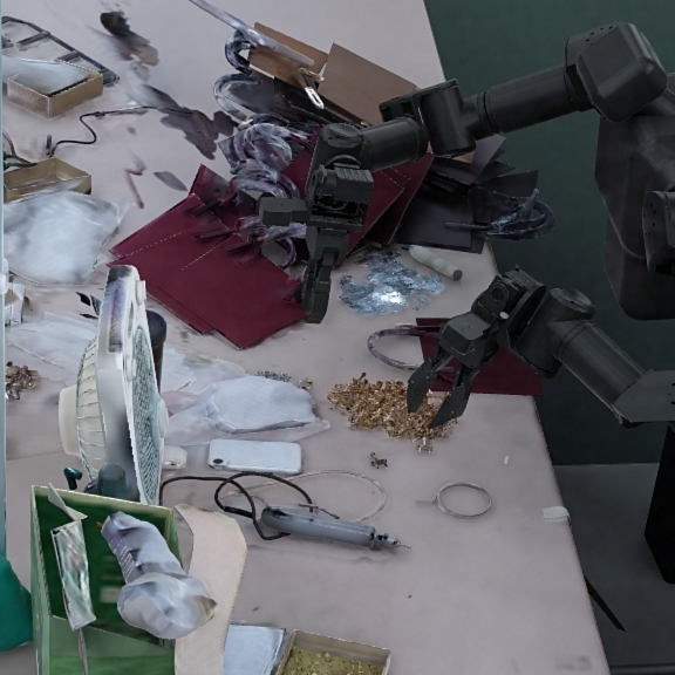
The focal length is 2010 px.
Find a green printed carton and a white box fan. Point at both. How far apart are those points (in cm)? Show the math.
Green printed carton: pixel (97, 588), depth ≈ 279.4 cm
White box fan: pixel (131, 424), depth ≈ 283.1 cm
Offset in the image plane ≈ 23.1 cm
Depth offset = 283.1 - 279.4 = 3.7 cm
Straight-line distance = √(offset in the image plane² + depth offset²) = √(23.1² + 3.7²) = 23.4 cm
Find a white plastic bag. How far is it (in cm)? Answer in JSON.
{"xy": [55, 237], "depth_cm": 365.3}
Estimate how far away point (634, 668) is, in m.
3.444
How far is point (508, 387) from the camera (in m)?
3.378
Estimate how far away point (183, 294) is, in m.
3.538
